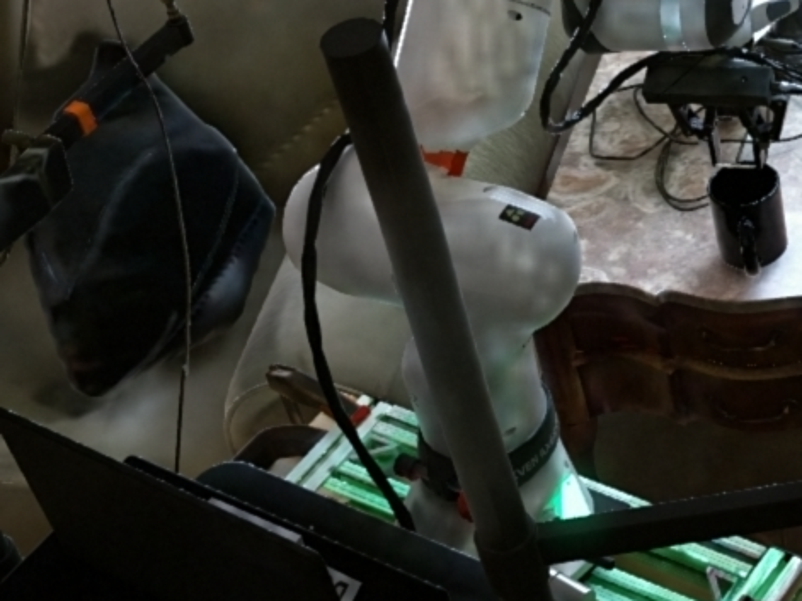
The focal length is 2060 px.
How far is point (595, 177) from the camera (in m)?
2.535
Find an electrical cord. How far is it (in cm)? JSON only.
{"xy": [666, 147], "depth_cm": 253.6}
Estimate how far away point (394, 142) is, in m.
1.085
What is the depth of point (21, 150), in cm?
203.2
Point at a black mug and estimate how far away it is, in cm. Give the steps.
Position in the image: (753, 211)
Edges: (713, 225), (784, 216)
Span in the image = √((784 − 713)² + (225 − 216)²) = 72 px
Physical span ≈ 8.1 cm
Depth = focal length × physical span / span in the image = 2060 × 8.1 / 72 = 231.8 cm
